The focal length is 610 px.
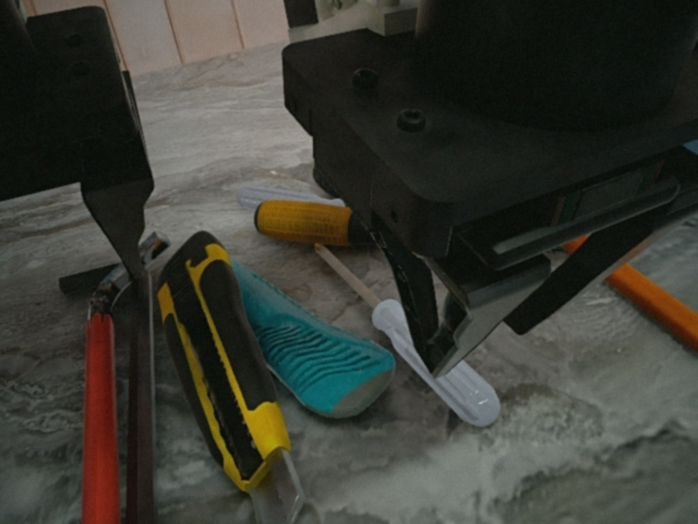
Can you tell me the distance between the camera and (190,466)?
0.722 ft

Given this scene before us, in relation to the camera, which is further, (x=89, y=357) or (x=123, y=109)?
(x=89, y=357)

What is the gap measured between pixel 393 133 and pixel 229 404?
0.143 metres

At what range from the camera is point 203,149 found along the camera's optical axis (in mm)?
475

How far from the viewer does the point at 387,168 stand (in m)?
0.109

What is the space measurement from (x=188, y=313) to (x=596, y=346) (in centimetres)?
16.9

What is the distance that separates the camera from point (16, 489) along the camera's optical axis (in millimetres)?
221

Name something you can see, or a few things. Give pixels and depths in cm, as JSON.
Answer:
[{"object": "dark hex key", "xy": [139, 513], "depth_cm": 19.4}, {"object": "clear handled screwdriver", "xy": [477, 395], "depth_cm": 21.3}, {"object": "orange handled screwdriver", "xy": [333, 225], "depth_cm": 31.9}]

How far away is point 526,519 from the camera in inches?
7.41

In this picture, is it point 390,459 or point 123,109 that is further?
point 390,459

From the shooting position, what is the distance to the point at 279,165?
431 millimetres

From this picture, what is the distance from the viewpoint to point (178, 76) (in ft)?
2.163

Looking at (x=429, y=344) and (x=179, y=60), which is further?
(x=179, y=60)

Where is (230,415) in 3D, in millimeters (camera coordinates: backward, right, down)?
(-221, -43, 55)

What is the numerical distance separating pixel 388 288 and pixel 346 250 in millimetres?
43

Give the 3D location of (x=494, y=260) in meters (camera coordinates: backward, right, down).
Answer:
(-0.119, 0.028, 0.000)

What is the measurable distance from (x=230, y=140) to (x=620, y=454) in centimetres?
37.0

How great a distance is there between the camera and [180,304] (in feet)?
0.878
